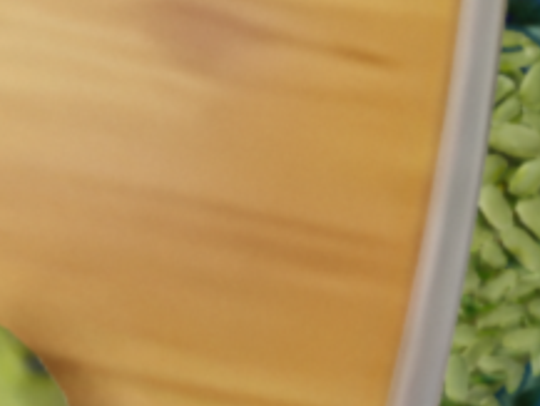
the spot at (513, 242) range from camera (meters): 0.297
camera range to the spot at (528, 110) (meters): 0.325
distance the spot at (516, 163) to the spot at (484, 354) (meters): 0.075
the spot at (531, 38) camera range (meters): 0.337
